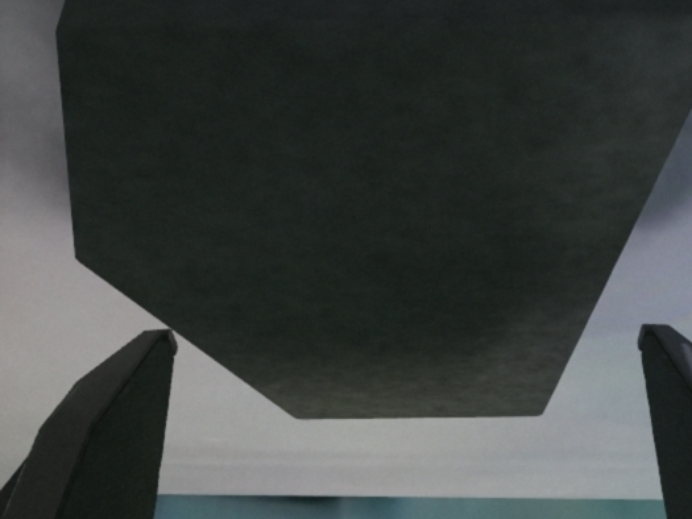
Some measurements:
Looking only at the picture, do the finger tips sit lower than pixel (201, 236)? yes
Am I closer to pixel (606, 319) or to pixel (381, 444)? pixel (606, 319)
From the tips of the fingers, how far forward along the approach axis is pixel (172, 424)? 2.5 in
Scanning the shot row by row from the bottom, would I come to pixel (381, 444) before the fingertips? yes
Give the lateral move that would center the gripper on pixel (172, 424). left by 3.5 in
